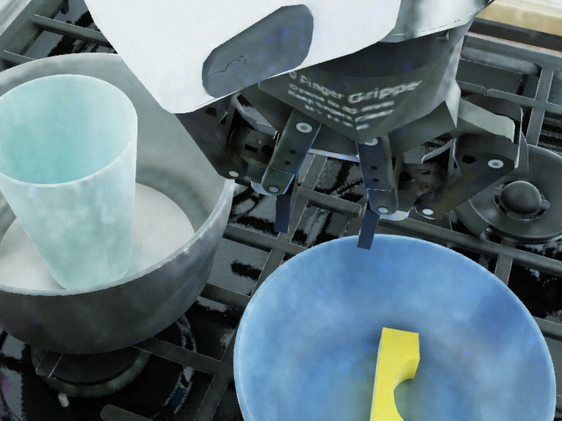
### Quick check: how far is the light green cup at (34, 151) from the surface at (521, 11)?
[a] 594 mm
[b] 1197 mm
[c] 146 mm
[d] 295 mm
a

### In the actual world, the surface at (455, 298) is how far from the surface at (273, 305)?
[a] 111 mm
[b] 61 mm
a

### the camera and the light green cup at (34, 151) less than 1000 mm apart?
[a] Yes
[b] No
a

### Next: the surface at (521, 11) or the surface at (73, 219), which is closer to the camera?
[a] the surface at (73, 219)
[b] the surface at (521, 11)
a

### Tell me the distance from the viewpoint to the surface at (455, 298).
[a] 704 mm
[b] 500 mm
b

### I want to know how far the surface at (251, 366) is from the camera.
[a] 468 mm
[b] 715 mm
a

